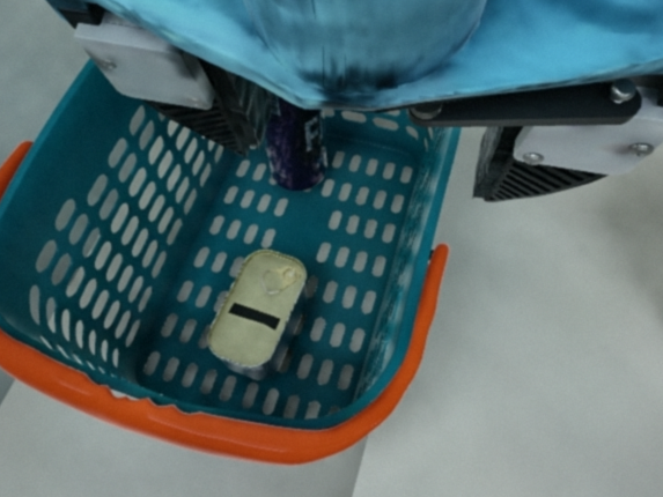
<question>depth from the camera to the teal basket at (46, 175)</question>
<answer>35.9 centimetres</answer>
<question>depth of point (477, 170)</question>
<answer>21.9 centimetres</answer>
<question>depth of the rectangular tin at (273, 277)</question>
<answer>47.6 centimetres</answer>
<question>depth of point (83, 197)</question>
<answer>39.7 centimetres</answer>
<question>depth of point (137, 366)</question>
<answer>48.8 centimetres</answer>
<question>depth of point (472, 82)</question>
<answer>12.0 centimetres</answer>
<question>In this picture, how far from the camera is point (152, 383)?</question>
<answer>48.3 centimetres</answer>
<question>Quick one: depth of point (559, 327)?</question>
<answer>35.0 centimetres</answer>
